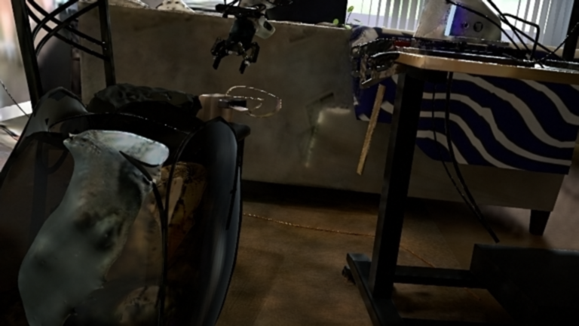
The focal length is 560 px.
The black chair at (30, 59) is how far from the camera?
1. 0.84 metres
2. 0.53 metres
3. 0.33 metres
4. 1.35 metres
4
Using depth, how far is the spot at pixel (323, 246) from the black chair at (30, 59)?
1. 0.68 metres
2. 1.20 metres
2
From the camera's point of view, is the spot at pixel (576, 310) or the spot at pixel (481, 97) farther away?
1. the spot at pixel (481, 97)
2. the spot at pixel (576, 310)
1
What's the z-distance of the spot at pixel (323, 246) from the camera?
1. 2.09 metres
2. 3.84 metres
1
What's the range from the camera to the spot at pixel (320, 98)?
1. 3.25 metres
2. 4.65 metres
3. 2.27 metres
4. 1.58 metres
3
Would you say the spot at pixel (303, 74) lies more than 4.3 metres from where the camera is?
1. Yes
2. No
2
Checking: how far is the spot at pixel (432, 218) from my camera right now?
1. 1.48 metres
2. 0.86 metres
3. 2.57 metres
3
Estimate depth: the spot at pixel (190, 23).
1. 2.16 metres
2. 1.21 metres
1
